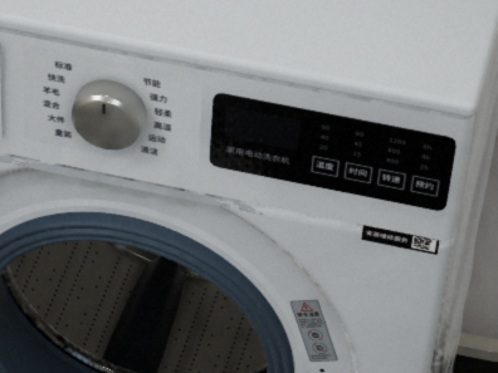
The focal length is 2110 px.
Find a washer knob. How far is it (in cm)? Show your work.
Location: (102, 106)
Edges: (75, 98), (142, 131)
Size in pixels = sqrt((142 - 75)^2 + (131 - 98)^2) = 75 px
Physical size: about 6.4 cm
Depth = focal length * physical size / size in pixels = 2110 * 6.4 / 75 = 180.1 cm
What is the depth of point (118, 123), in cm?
181.7
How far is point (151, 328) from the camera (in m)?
2.383
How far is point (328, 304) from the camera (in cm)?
195.4
